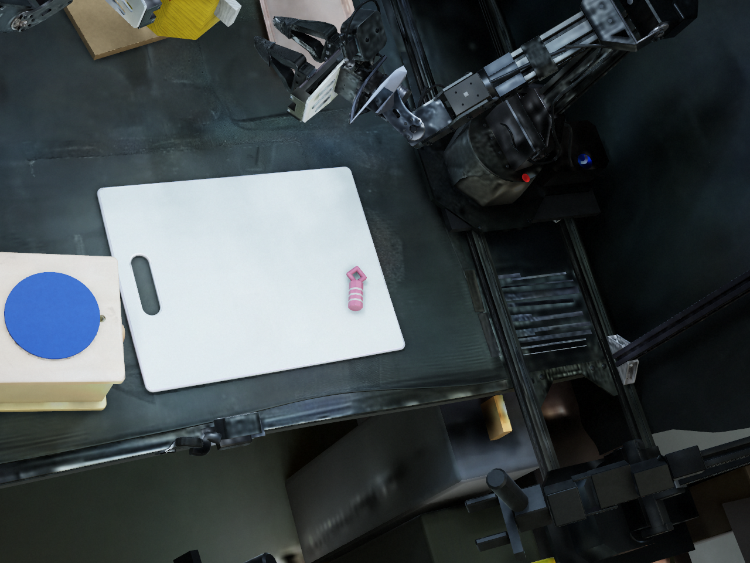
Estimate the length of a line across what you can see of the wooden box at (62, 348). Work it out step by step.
Physical size: about 18.3 cm
Opposite edges: (62, 254), (62, 411)
Apparent size = 411 - 254 = 157 px
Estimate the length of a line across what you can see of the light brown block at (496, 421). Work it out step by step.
Physical size: about 5.7 cm
Opposite edges: (490, 398), (501, 436)
Apparent size = sqrt((501 - 490)^2 + (436 - 398)^2) = 40 px
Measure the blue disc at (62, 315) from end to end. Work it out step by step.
Physical size: about 10.2 cm
Opposite edges: (4, 315), (100, 315)
Apparent size = 100 - 4 = 96 px
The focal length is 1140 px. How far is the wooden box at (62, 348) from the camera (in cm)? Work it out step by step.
Depth = focal length * physical size / apparent size = 1140 * 18.3 / 157 = 132.9 cm
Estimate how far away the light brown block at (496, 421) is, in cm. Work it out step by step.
Depth = focal length * physical size / apparent size = 1140 * 5.7 / 40 = 162.4 cm
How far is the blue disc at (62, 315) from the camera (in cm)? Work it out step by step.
Depth = focal length * physical size / apparent size = 1140 * 10.2 / 96 = 121.1 cm
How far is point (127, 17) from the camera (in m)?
1.26
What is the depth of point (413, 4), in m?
1.80
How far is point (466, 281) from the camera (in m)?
1.63
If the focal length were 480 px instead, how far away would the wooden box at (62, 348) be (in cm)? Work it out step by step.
Depth = focal length * physical size / apparent size = 480 * 18.3 / 157 = 55.9 cm
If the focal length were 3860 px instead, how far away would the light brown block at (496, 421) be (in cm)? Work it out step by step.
Depth = focal length * physical size / apparent size = 3860 * 5.7 / 40 = 550.0 cm
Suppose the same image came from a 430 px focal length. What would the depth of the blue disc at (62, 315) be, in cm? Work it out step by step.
Depth = focal length * physical size / apparent size = 430 * 10.2 / 96 = 45.7 cm
